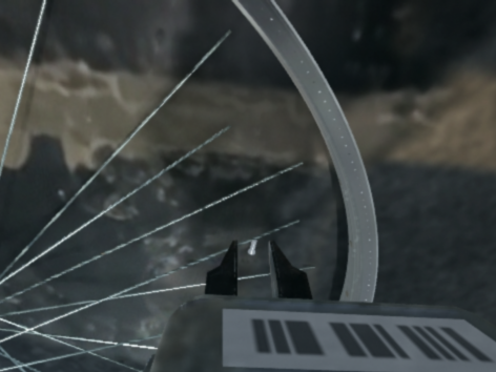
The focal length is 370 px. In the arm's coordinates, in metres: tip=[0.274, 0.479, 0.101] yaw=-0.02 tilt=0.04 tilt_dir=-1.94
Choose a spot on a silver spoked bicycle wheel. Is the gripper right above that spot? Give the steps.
Silver spoked bicycle wheel: at (305, 83)
Where the gripper would land: (250, 172)
Offset right in the image ≈ 0.020 m
Offset up in the image ≈ 0.076 m
Image right, in the arm's axes = (cos(yaw), sin(yaw)) = (cos(-0.02), sin(-0.02)) = (1.000, -0.020)
Image up, in the arm's axes = (-sin(yaw), cos(yaw)) = (0.020, 1.000)
Move = offset right · image right + offset up · image up = 0.020 · (1.000, -0.020) + 0.076 · (0.020, 1.000) = (0.022, 0.076) m
Goal = tip + move = (0.274, 0.479) + (0.022, 0.076) = (0.296, 0.555) m
Distance to move = √(0.022² + 0.076²) = 0.079 m
Lined up (within 0.02 m)? 0.079 ≥ 0.02, so no
